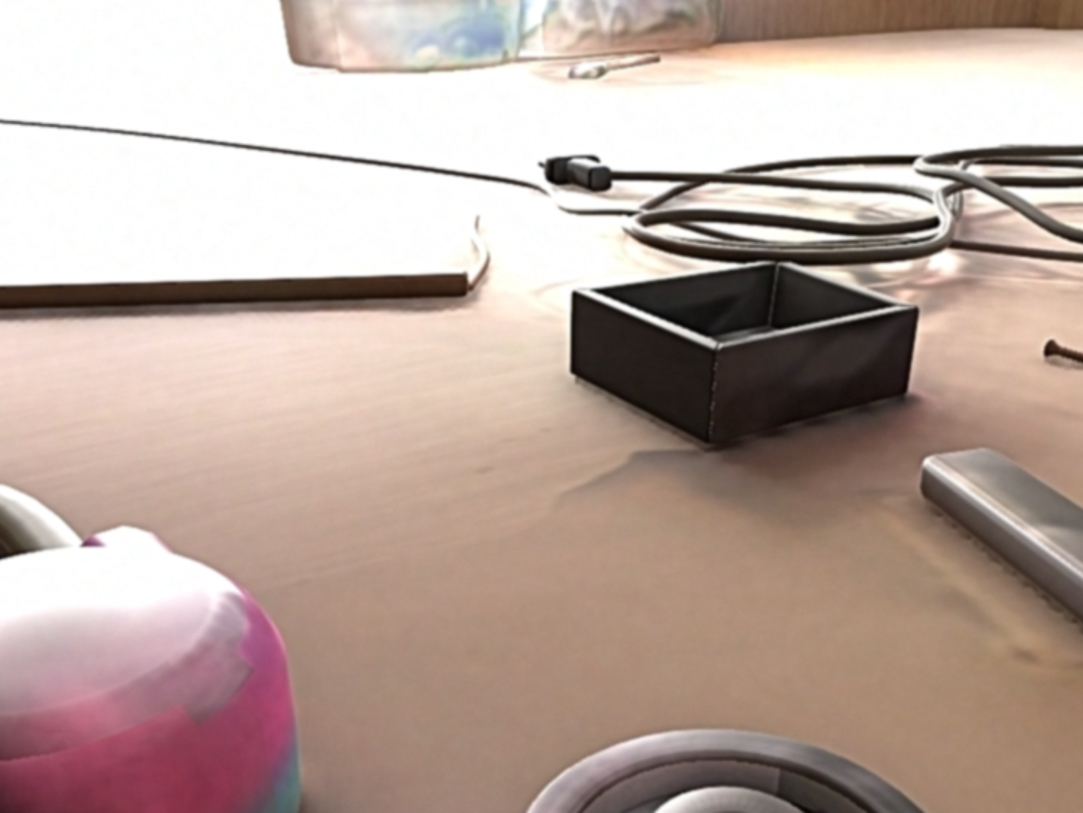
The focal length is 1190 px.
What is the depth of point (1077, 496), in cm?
28.9
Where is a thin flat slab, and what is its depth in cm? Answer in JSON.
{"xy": [169, 293], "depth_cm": 45.5}
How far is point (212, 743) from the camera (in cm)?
16.0
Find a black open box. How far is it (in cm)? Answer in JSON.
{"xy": [677, 344], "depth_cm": 32.3}
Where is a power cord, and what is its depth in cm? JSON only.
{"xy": [566, 171], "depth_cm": 66.8}
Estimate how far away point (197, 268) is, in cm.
51.8
